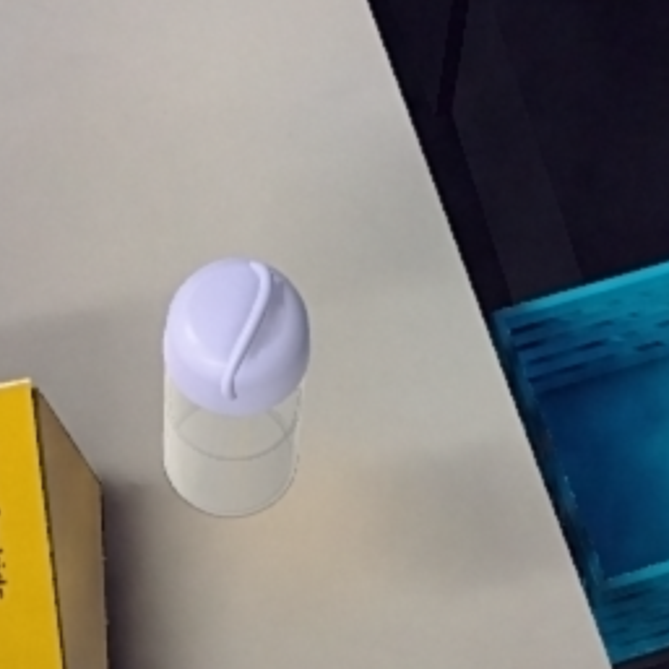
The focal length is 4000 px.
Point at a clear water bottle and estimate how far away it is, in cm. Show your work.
Position in the image: (232, 477)
Endpoints: (164, 439), (299, 450)
Apparent size = sqrt((299 - 164)**2 + (450 - 439)**2) = 135 px
Real size ~ 6.1 cm
Distance = focal length * real size / apparent size = 4000 * 6.1 / 135 = 180.7 cm
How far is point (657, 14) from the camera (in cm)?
262.9
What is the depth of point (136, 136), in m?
1.926
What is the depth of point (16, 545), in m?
1.738
